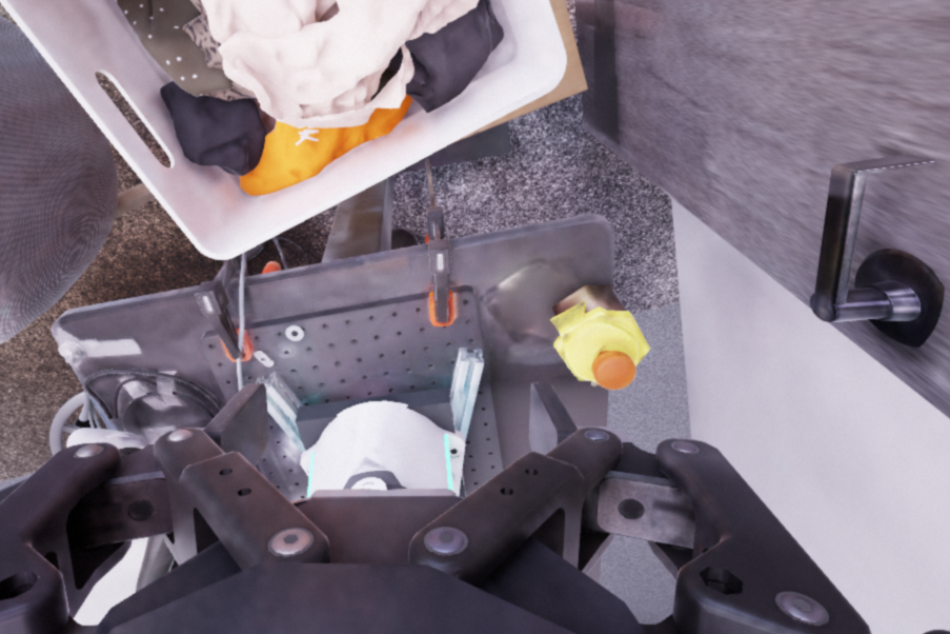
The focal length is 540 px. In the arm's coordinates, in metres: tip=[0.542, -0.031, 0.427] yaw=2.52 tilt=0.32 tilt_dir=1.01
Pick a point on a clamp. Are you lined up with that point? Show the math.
Clamp: at (436, 231)
Where the gripper would land: (408, 109)
Gap right in the picture ~ 0.027 m
Gap up in the picture ~ -0.094 m
Picture right, in the arm's axes = (cos(yaw), sin(yaw)) = (cos(2.52), sin(2.52)) = (-0.813, 0.582)
Picture up, in the arm's axes = (-sin(yaw), cos(yaw)) = (-0.582, -0.813)
Move = gap right * picture right + gap up * picture up = 0.027 * (-0.813, 0.582) + (-0.094) * (-0.582, -0.813) = (0.033, 0.092) m
Goal = tip + move = (0.542, -0.031) + (0.033, 0.092) = (0.575, 0.061) m
Distance to move = sqrt(0.033**2 + 0.092**2) = 0.098 m
Lined up (within 0.02 m)? 0.098 >= 0.02, so no
